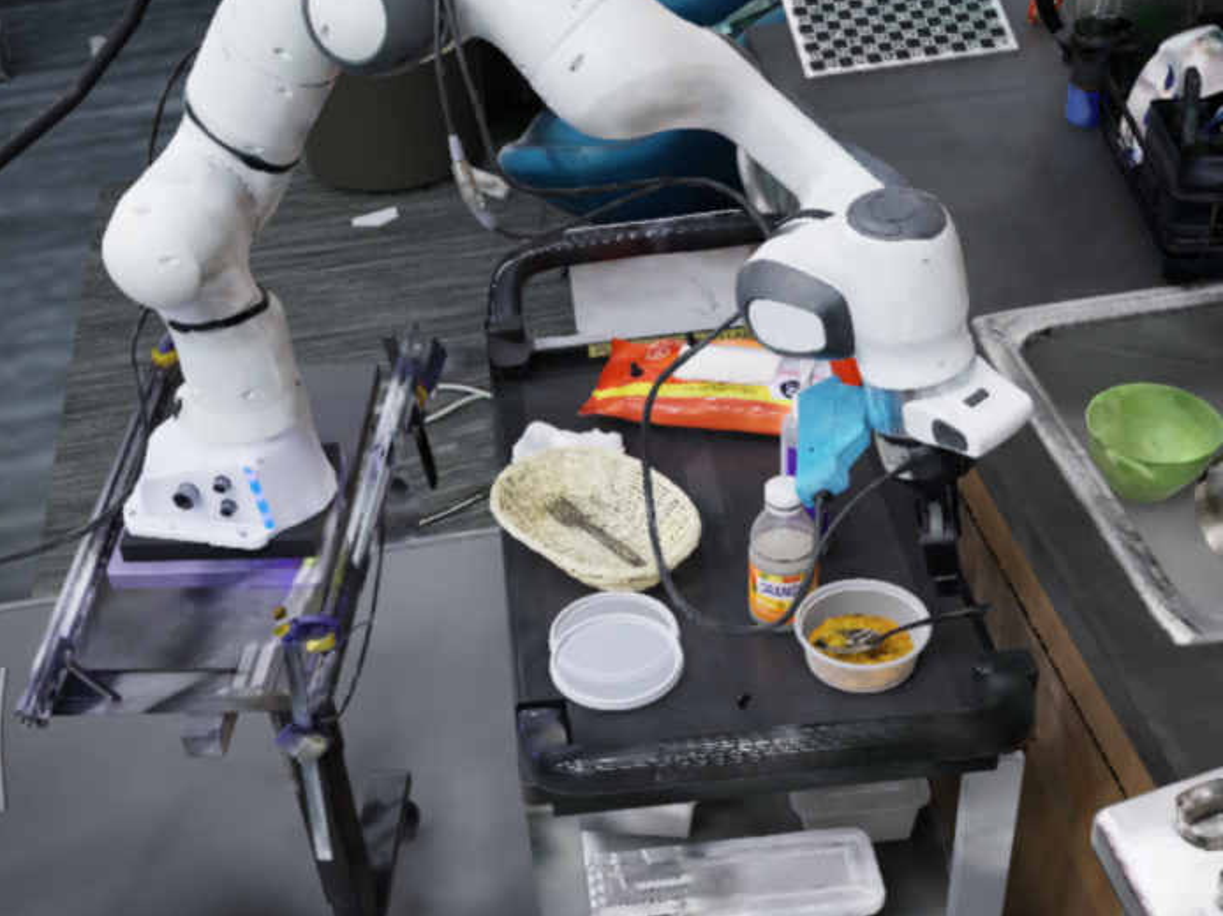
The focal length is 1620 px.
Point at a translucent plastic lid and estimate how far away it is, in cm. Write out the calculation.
Position in the image: (598, 668)
Opposite edges: (549, 661), (683, 661)
Span in pixels = 683 - 549 = 134 px
Actual span ≈ 12.0 cm
Depth = focal length × actual span / span in pixels = 1620 × 12.0 / 134 = 145.1 cm
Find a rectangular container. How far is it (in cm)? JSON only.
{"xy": [707, 908], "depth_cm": 156.2}
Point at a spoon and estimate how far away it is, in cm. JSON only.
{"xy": [869, 636], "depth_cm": 144.7}
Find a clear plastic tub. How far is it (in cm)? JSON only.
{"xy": [825, 606], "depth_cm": 147.2}
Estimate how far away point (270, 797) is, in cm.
251.2
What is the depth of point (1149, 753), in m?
1.313
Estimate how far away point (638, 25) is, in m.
1.194
